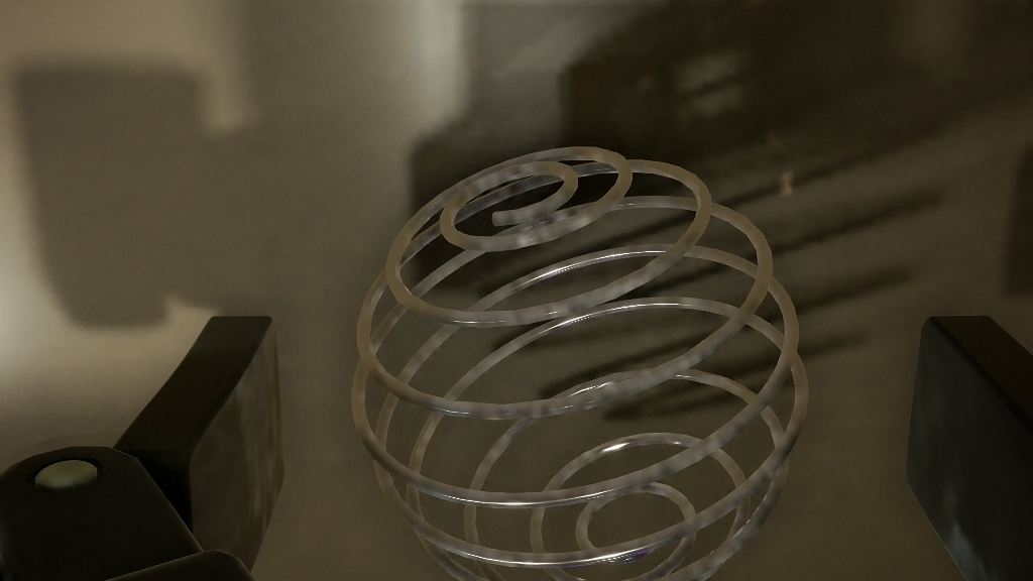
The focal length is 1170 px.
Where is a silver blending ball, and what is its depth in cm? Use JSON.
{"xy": [584, 308], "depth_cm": 11.1}
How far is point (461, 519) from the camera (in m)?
0.174
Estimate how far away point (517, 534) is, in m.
0.175
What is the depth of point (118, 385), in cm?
16.7
